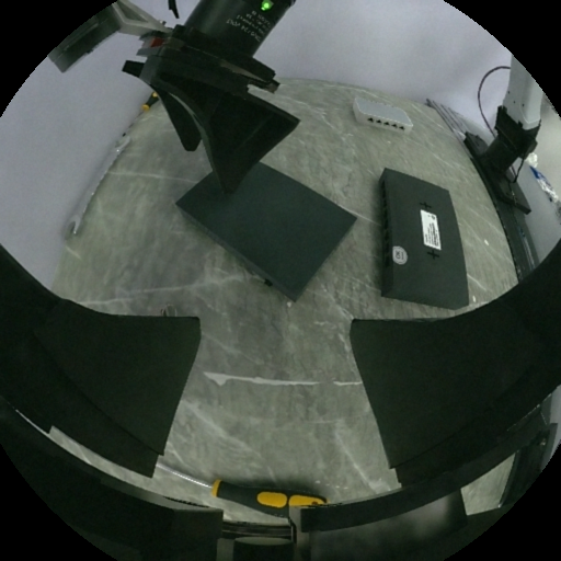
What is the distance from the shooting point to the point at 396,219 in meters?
0.201

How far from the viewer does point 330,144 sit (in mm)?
274

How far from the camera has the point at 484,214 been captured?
24.4 centimetres

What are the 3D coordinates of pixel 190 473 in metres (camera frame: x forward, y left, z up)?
(0.143, 0.086, -0.183)

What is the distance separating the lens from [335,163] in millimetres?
259

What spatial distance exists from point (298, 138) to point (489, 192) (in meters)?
0.367

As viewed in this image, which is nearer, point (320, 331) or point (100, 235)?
point (320, 331)

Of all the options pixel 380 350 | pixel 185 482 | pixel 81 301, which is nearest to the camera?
pixel 380 350

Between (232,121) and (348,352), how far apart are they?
199mm

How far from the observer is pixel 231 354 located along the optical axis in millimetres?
184

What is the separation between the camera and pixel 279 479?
0.145 meters

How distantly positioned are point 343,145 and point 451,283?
0.235m

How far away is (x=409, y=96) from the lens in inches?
16.18

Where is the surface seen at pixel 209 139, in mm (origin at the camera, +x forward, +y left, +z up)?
(106, 41, 81)

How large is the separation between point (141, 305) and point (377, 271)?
0.242m

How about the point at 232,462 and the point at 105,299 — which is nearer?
the point at 232,462

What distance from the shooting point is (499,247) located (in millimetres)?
225
